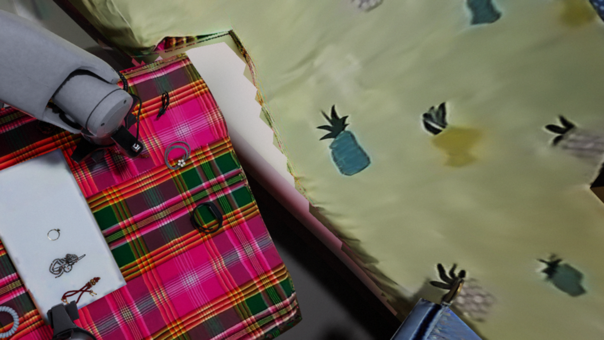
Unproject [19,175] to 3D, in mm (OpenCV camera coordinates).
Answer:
(-504, 10, 937)

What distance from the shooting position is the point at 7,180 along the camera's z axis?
0.930 meters

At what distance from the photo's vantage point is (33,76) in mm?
655

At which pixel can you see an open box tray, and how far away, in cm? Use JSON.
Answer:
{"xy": [34, 200], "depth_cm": 94.3}

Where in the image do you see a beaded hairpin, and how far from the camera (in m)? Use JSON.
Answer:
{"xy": [59, 269], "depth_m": 0.947}

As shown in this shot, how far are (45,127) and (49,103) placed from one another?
0.256 meters

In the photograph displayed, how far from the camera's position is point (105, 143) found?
34.60 inches

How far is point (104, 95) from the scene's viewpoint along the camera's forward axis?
2.378 feet

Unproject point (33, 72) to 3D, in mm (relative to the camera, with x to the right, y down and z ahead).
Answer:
(-333, -120, 652)

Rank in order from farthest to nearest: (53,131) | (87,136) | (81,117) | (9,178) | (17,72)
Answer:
(53,131), (9,178), (87,136), (81,117), (17,72)

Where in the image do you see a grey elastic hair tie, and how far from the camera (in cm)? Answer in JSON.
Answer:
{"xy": [181, 164], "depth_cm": 106.6}

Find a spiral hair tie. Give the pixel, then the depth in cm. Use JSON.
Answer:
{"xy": [15, 317], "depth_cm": 94.1}

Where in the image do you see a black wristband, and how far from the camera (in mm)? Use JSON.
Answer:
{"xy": [211, 208], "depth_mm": 1076}

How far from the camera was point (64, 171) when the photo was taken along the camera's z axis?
3.167 feet

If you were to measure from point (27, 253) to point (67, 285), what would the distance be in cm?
8.9

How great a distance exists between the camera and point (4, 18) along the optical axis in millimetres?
625

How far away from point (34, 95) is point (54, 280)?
16.48 inches

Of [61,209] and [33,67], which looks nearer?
[33,67]

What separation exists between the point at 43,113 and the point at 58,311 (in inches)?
11.36

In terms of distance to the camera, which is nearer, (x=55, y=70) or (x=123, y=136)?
(x=55, y=70)

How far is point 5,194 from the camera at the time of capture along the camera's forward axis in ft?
3.042

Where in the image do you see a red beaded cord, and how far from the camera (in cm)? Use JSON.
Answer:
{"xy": [94, 279], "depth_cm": 96.7}

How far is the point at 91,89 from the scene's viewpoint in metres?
0.722
